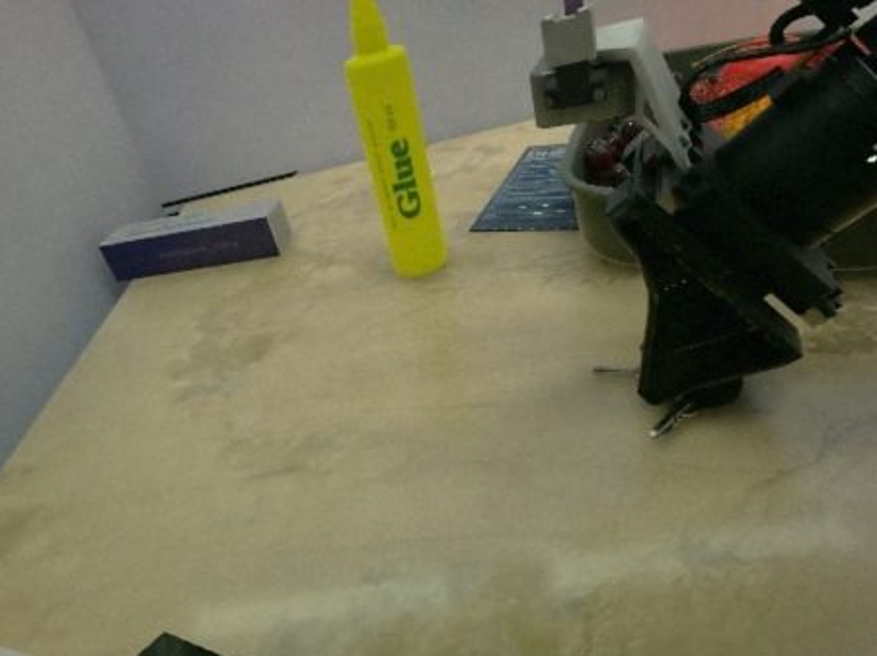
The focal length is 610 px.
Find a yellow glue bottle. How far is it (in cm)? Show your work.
Location: (398, 121)
Edges: (373, 52), (418, 276)
Apparent size = √((418 − 373)² + (276 − 52)²) = 228 px
Physical size ≈ 16.7 cm
Depth = focal length × physical size ÷ apparent size = 610 × 16.7 ÷ 228 = 44.7 cm
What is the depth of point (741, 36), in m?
0.708
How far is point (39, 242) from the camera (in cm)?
56.0
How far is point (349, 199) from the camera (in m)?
0.684
